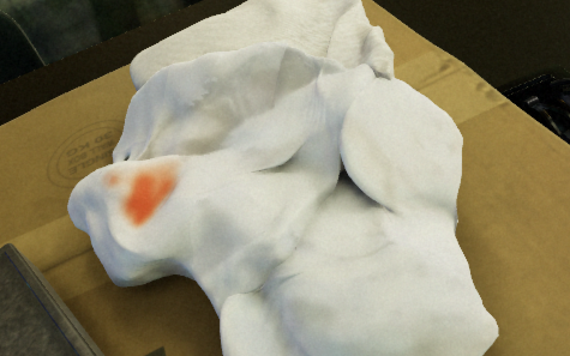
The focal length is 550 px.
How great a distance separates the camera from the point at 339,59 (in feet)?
0.855

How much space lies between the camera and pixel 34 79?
1006 millimetres

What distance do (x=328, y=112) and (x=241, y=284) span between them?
81 millimetres

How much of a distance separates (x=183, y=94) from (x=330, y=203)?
0.098 metres

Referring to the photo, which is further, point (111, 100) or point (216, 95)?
point (111, 100)

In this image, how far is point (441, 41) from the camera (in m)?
0.771

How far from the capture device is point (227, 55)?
0.271 m

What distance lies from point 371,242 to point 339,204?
0.088 ft

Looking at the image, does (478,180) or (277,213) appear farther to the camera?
(478,180)

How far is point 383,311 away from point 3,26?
1391mm

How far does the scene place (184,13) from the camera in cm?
102.6

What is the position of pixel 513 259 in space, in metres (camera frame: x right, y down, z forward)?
(0.096, 0.034, 0.238)

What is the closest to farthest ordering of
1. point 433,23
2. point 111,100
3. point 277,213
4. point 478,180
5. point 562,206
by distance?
point 277,213
point 562,206
point 478,180
point 111,100
point 433,23

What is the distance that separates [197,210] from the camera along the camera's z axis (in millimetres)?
233

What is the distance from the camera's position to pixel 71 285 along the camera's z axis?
0.289 metres

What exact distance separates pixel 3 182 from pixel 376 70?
0.894 ft

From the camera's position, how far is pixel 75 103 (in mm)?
411

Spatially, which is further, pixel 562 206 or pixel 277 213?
pixel 562 206

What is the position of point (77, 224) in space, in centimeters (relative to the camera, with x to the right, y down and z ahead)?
(-10.8, 2.4, 28.0)

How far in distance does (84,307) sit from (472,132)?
21.9 cm

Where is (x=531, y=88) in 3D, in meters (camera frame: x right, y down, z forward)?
(0.291, -0.107, 0.666)

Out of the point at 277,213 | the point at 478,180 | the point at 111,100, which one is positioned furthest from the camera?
the point at 111,100

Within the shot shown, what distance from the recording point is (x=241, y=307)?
0.741 ft
